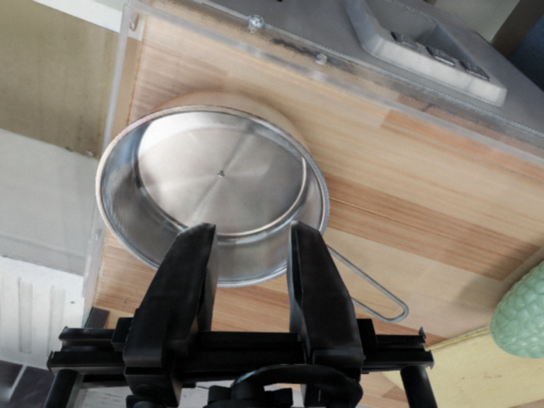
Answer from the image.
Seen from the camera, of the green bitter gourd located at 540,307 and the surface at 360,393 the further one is the green bitter gourd located at 540,307.
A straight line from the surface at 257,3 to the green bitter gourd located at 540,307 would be 235mm long.
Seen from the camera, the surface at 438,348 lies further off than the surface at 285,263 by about 83mm.
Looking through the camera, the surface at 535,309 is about 208mm away.
